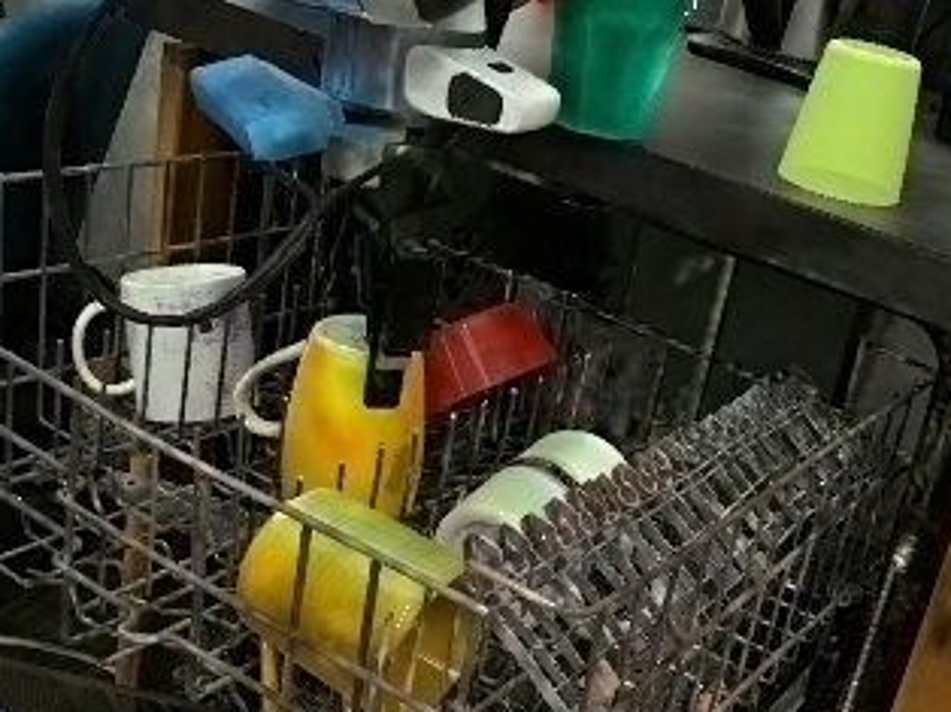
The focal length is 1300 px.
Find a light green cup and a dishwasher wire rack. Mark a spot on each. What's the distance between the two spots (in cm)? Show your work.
Light green cup: pixel (855, 131), depth ≈ 75.9 cm
Dishwasher wire rack: pixel (619, 389), depth ≈ 97.8 cm
Difference in the image plane ≈ 20.6 cm
Depth difference = 97.8 − 75.9 = 21.9 cm
Total distance = √(difference in the image plane² + depth difference²) = √(20.6² + 21.9²) = 30.1 cm
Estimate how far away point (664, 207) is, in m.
0.787
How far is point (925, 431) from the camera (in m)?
0.803
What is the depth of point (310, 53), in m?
0.893
